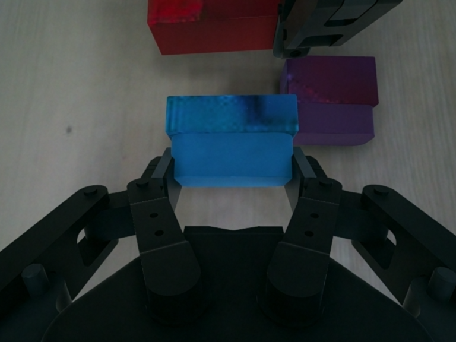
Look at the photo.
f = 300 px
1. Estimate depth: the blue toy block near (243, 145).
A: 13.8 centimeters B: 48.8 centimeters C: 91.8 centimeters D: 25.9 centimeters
A
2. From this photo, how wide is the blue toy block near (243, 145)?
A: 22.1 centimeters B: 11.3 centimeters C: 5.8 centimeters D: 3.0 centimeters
C
